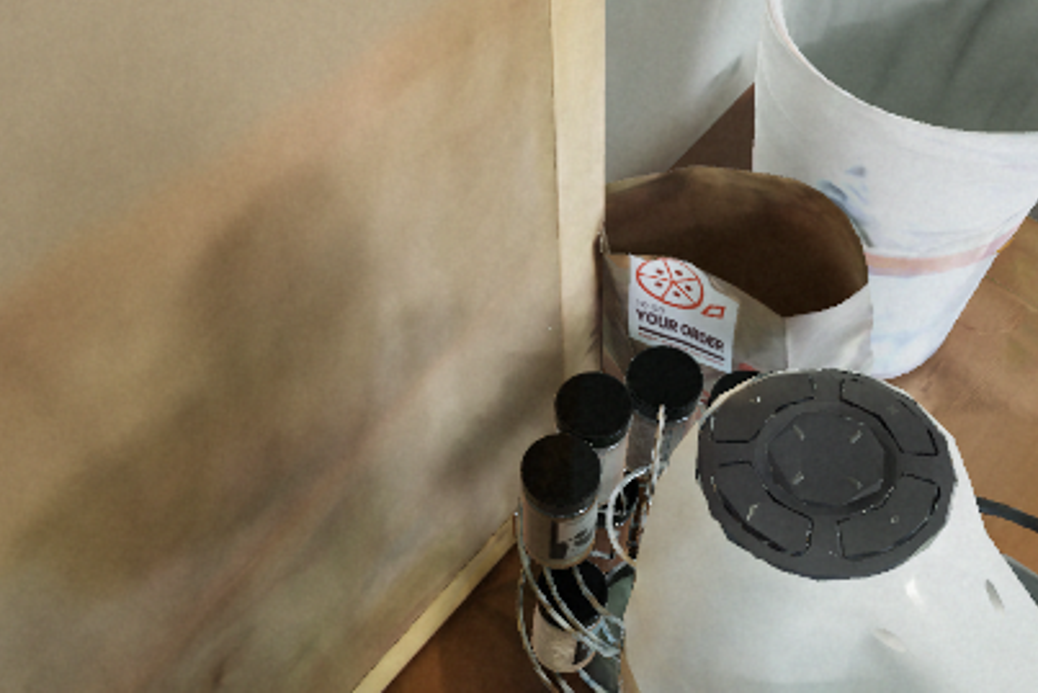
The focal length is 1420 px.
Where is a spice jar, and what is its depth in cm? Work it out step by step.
Position in the image: (565, 495)
Edges: (523, 501), (596, 501)
Size in pixels = 596 - 523 = 73 px
True size ≈ 4.1 cm
Depth = focal length · true size / size in pixels = 1420 · 4.1 / 73 = 79.8 cm
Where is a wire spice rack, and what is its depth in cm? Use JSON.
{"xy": [619, 586], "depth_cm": 98.1}
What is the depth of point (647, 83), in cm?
115.5
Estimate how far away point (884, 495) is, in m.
0.369
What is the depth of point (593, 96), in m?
0.750
